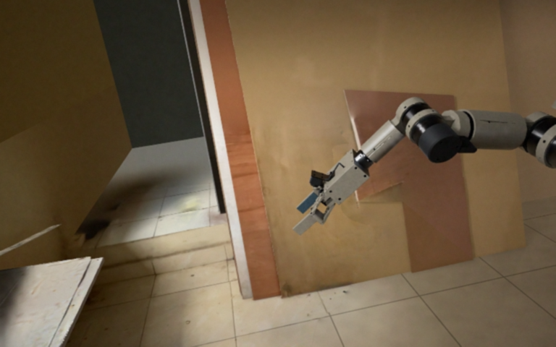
Could you estimate how far the surface at [266, 239] is from the camera?
roughly 5.8 feet
distance camera the surface at [465, 181]
roughly 6.0 feet
Roughly how much farther back than the surface at [432, 111] is the surface at [363, 24]?
roughly 3.4 feet
Where along the depth axis is the surface at [218, 109], counting from the camera?
roughly 5.6 feet
